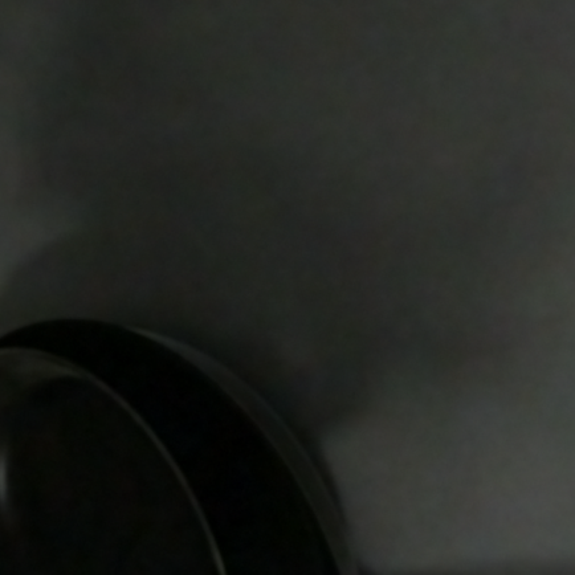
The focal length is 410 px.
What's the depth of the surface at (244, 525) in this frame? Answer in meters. 0.175
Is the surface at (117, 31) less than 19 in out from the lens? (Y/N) Y
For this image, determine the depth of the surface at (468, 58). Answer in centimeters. 16.6
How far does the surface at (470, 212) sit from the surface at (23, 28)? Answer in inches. 10.7
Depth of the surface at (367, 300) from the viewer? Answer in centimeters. 17.0
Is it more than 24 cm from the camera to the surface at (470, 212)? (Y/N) N
